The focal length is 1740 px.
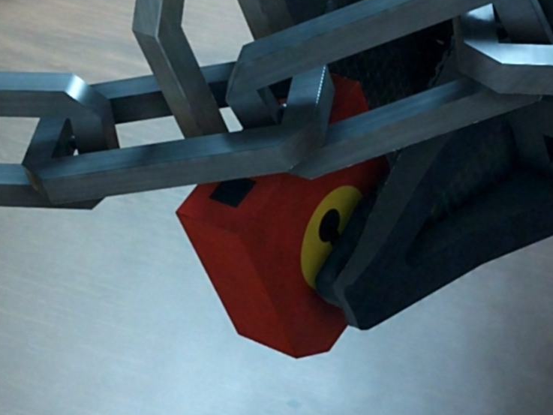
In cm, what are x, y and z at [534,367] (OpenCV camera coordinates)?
(7.2, 4.5, 48.6)

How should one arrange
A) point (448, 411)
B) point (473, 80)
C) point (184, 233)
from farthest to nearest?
point (184, 233)
point (448, 411)
point (473, 80)

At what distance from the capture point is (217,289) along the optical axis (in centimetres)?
35.0

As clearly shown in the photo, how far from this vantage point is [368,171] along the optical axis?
0.35 m

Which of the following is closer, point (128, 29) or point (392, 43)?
point (392, 43)

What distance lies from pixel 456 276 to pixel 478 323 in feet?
0.45

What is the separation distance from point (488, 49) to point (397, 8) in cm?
1.7

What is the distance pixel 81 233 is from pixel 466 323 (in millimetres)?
119

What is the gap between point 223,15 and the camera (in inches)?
24.59

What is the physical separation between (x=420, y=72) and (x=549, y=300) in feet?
0.41

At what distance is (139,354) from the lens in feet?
1.59

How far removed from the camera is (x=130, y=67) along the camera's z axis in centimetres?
59.6

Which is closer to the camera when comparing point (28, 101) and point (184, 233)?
point (28, 101)

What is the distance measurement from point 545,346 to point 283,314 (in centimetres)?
16.8

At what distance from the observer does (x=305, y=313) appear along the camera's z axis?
35.0 centimetres

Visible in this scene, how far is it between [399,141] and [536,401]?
0.608ft

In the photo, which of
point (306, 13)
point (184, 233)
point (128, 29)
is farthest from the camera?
point (128, 29)

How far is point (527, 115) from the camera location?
1.216 ft

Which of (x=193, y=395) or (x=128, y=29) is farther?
(x=128, y=29)

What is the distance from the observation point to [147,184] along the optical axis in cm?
30.7

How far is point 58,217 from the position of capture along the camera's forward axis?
20.90 inches

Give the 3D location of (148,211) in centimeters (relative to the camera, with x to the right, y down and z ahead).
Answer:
(-3.9, 0.1, 53.5)

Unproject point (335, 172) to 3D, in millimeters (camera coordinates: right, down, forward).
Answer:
(12, -7, 344)
